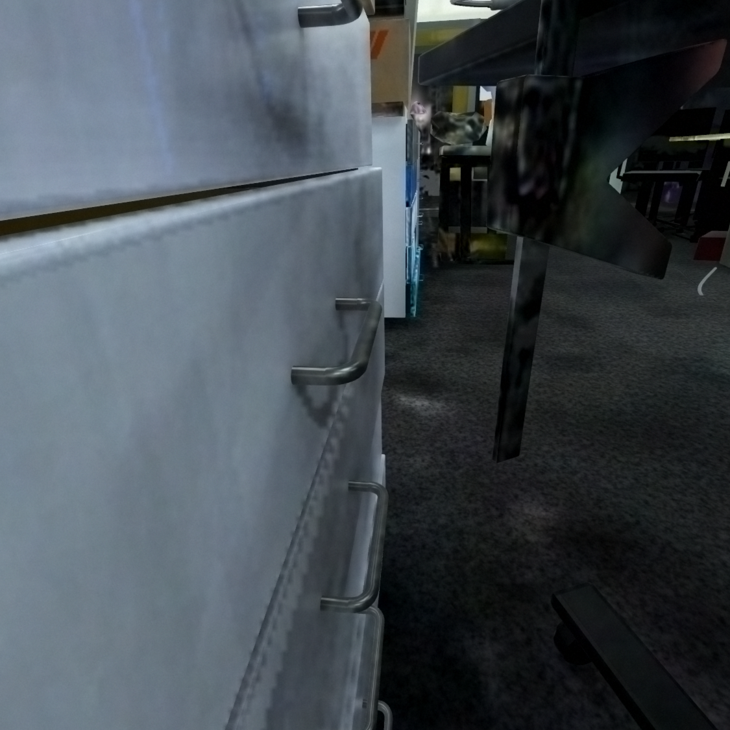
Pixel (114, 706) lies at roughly 7.9 cm from the camera.
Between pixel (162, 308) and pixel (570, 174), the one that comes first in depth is pixel (162, 308).
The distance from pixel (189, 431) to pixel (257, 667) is 9.7 cm.
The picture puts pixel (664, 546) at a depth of 83.3 cm.
